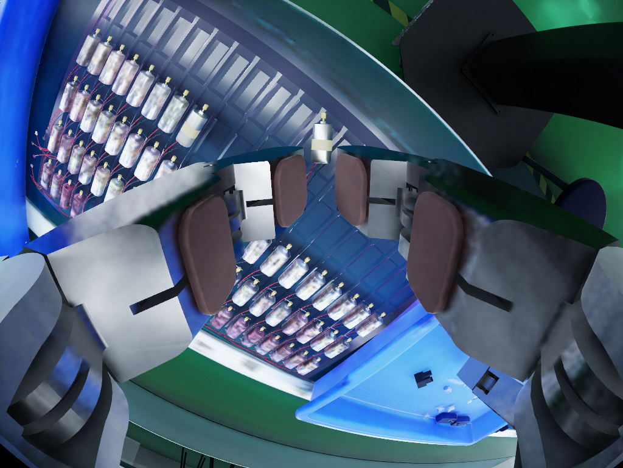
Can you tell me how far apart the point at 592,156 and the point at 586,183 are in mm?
842

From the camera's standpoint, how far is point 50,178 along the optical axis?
16.2 cm

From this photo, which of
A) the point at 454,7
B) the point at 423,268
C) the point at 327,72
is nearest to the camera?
the point at 423,268

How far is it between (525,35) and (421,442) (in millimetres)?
847

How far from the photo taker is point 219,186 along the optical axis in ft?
0.238

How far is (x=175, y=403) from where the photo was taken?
0.377 meters

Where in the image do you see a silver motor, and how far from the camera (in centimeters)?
(345,345), 22.8 centimeters

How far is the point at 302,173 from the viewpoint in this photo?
0.128 m

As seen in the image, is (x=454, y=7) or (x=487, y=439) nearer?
(x=454, y=7)

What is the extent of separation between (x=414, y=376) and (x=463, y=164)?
25.9 cm

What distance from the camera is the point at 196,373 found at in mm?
319

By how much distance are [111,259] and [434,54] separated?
771 mm

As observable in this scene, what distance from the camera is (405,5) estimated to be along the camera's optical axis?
657mm

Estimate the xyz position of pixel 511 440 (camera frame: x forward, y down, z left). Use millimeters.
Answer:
(575, 735, -713)

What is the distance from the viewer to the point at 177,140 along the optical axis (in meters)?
0.149

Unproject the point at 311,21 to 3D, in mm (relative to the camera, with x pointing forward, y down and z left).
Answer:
(142, -141, 0)

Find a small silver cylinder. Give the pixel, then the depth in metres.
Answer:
(323, 139), 0.145 metres

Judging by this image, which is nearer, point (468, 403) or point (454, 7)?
point (468, 403)

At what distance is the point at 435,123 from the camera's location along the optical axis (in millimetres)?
171
